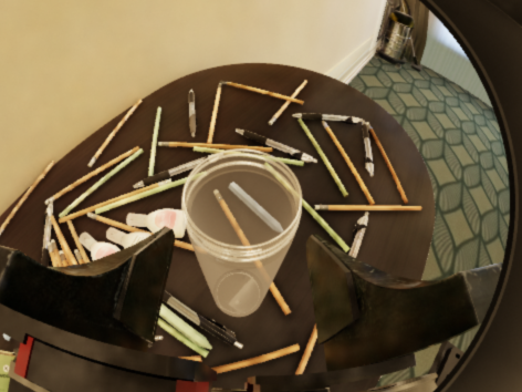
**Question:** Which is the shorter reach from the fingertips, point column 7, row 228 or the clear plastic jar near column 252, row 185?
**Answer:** The clear plastic jar

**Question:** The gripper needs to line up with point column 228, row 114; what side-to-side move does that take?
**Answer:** Left: 3.1 centimeters

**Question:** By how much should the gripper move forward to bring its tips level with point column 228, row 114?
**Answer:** 32.9 centimeters

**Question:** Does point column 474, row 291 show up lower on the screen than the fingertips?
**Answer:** Yes

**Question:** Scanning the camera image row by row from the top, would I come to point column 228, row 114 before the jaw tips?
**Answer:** Yes

